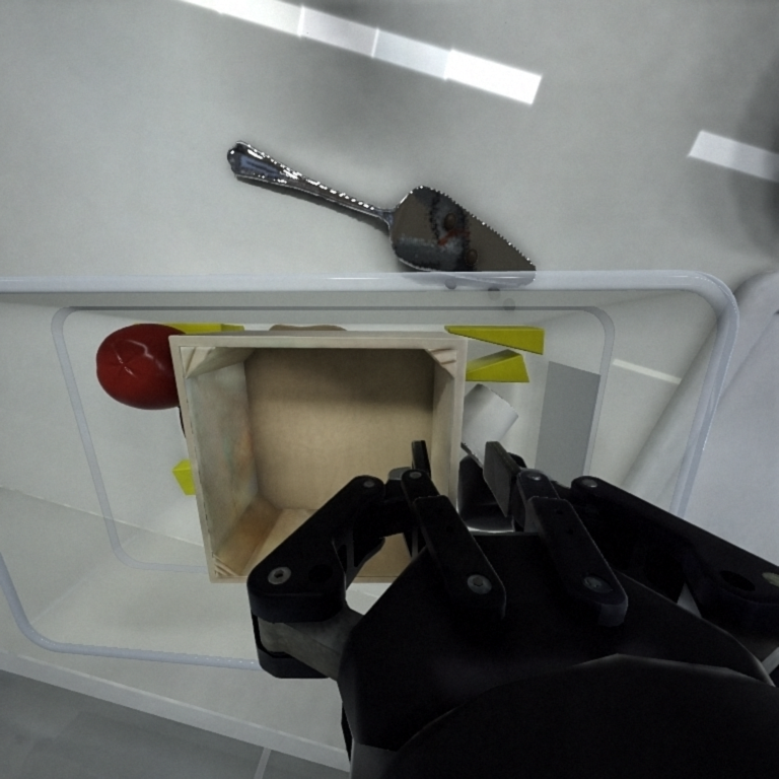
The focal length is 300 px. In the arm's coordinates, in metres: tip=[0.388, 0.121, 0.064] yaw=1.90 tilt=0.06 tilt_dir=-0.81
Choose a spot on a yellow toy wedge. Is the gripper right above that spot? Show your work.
Yellow toy wedge: at (514, 365)
Going straight down, the gripper lands at: (442, 418)
Error right in the picture ~ 0.042 m
Error up in the picture ~ 0.044 m
Picture right, in the arm's axes = (cos(yaw), sin(yaw)) = (cos(1.90), sin(1.90)) = (-0.323, 0.946)
Picture up, in the arm's axes = (-sin(yaw), cos(yaw)) = (-0.946, -0.323)
Move = error right * picture right + error up * picture up = 0.042 * (-0.323, 0.946) + 0.044 * (-0.946, -0.323) = (-0.055, 0.026) m
New position = tip + move = (0.388, 0.121) + (-0.055, 0.026) = (0.333, 0.147) m
Length of the move = sqrt((-0.055)**2 + 0.026**2) = 0.061 m
Lined up (within 0.02 m)? 0.061 >= 0.02, so no
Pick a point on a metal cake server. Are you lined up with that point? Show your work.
Metal cake server: at (415, 224)
Going straight down, the gripper lands at: (442, 418)
Error right in the picture ~ -0.021 m
Error up in the picture ~ 0.133 m
Picture right, in the arm's axes = (cos(yaw), sin(yaw)) = (cos(1.90), sin(1.90)) = (-0.323, 0.946)
Picture up, in the arm's axes = (-sin(yaw), cos(yaw)) = (-0.946, -0.323)
Move = error right * picture right + error up * picture up = -0.021 * (-0.323, 0.946) + 0.133 * (-0.946, -0.323) = (-0.119, -0.063) m
New position = tip + move = (0.388, 0.121) + (-0.119, -0.063) = (0.269, 0.058) m
Length of the move = sqrt((-0.119)**2 + (-0.063)**2) = 0.135 m
Lined up (within 0.02 m)? 0.135 >= 0.02, so no
